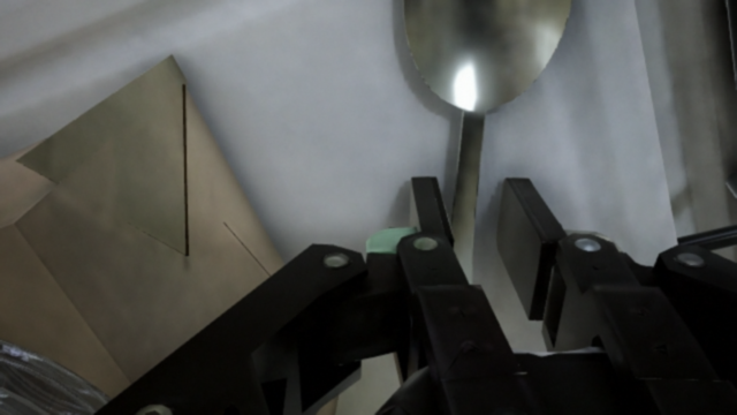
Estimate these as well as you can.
pixel (501, 7) depth estimate: 14.8 centimeters
pixel (266, 397) depth value: 10.9 centimeters
Distance (pixel (113, 248), pixel (501, 7)): 10.2 centimeters
depth order pixel (546, 110) vs pixel (327, 344) - farther: pixel (546, 110)
depth gap pixel (340, 90) vs pixel (446, 239): 3.4 centimeters
pixel (546, 110) to pixel (446, 239) dist: 5.3 centimeters
est. distance pixel (340, 90) to pixel (327, 344): 7.2 centimeters
pixel (113, 248) camera range: 12.0 centimeters
